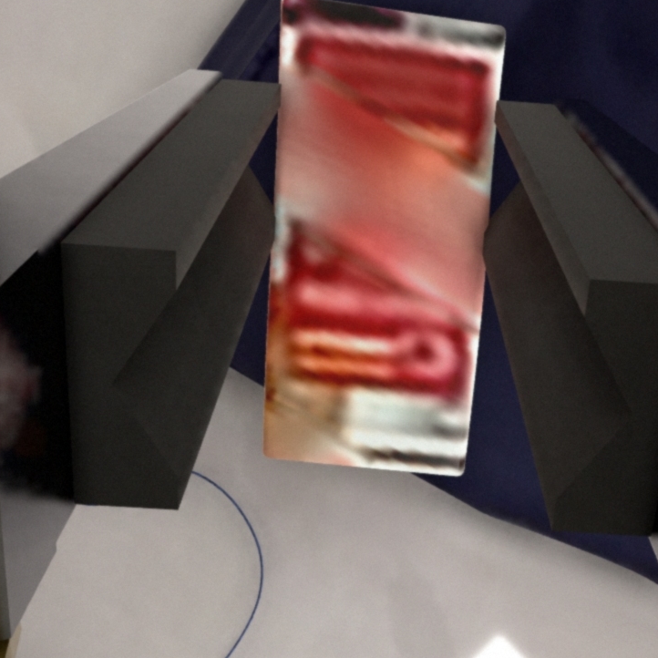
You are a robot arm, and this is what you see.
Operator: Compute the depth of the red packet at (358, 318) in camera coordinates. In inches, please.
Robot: 5.3 in
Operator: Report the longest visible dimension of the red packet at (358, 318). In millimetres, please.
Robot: 61 mm
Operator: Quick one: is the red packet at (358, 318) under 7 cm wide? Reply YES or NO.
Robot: YES
